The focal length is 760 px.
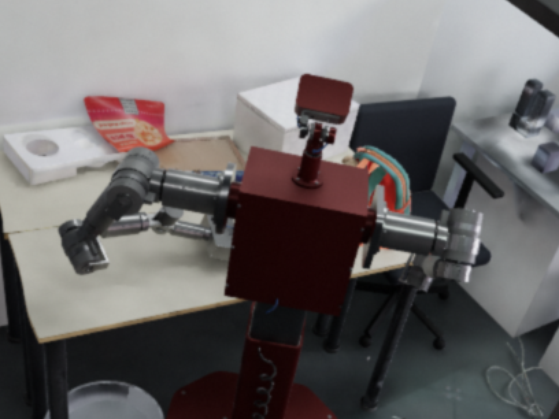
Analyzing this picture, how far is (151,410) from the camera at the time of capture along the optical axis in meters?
2.57

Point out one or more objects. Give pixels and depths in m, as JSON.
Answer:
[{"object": "red food pouch", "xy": [144, 130], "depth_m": 2.449}, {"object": "white foam block", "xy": [65, 152], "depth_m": 2.326}]

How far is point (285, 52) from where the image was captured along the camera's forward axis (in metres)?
2.62

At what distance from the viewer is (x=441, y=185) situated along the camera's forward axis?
11.191 ft

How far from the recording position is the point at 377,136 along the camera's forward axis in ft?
9.43

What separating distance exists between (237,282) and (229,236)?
17.65 inches

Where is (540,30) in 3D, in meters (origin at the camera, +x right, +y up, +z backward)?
(1.071, 0.728, -3.070)

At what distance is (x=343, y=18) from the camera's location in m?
2.63

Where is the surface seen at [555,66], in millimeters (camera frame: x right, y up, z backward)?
(1201, 619, -3242)

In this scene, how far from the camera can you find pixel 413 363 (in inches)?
116.90

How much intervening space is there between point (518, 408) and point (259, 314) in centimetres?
157.5

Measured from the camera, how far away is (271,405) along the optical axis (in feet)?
6.31

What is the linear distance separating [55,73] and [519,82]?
1909 mm

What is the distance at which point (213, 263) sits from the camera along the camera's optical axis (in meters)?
2.12

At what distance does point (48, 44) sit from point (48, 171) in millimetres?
363
